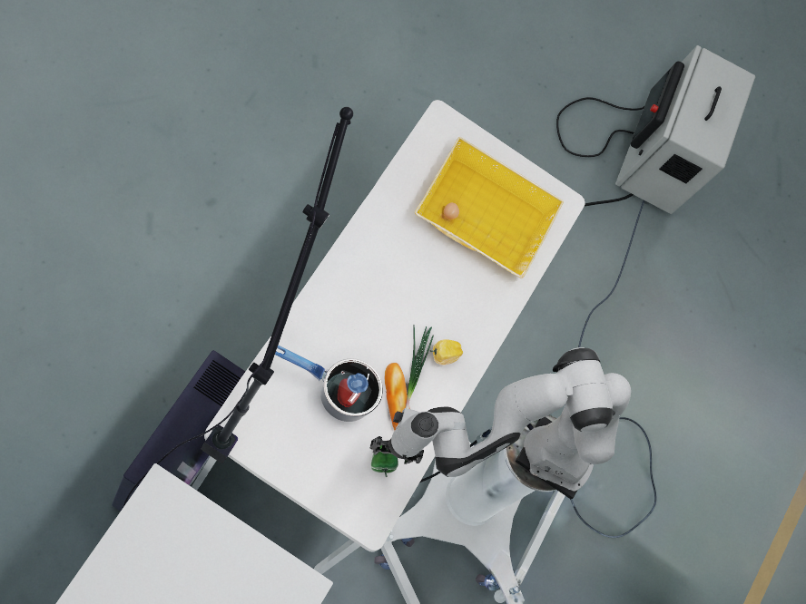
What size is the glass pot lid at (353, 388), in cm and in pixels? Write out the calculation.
Actual span ≈ 17.4 cm
Edge pixels: (353, 358), (353, 416)
Apparent span = 416 - 358 = 58 px
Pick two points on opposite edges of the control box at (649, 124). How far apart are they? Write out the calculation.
Actual span ≈ 56.4 cm
Edge pixels: (617, 185), (687, 55)
Apparent span = sqrt((687 - 617)^2 + (185 - 55)^2) = 148 px
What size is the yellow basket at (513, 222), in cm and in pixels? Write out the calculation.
Actual span ≈ 39.6 cm
Edge pixels: (435, 175), (544, 239)
Apparent span = sqrt((544 - 435)^2 + (239 - 175)^2) = 126 px
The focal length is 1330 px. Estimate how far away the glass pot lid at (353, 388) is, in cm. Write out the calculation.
Depth = focal length * actual span / apparent span = 1330 * 17.4 / 58 = 399.0 cm
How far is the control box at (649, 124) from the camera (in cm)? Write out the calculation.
Depth = focal length * actual span / apparent span = 1330 * 56.4 / 148 = 506.8 cm
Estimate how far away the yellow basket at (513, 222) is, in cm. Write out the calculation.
Depth = focal length * actual span / apparent span = 1330 * 39.6 / 126 = 418.0 cm
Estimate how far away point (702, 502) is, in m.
4.927
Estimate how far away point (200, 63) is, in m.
5.035
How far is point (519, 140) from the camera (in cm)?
527.5
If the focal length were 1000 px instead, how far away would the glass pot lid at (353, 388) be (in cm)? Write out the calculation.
Depth = focal length * actual span / apparent span = 1000 * 17.4 / 58 = 300.0 cm
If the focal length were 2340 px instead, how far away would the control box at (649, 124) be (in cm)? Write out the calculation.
Depth = focal length * actual span / apparent span = 2340 * 56.4 / 148 = 891.7 cm
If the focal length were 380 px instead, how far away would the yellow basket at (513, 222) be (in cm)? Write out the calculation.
Depth = focal length * actual span / apparent span = 380 * 39.6 / 126 = 119.4 cm
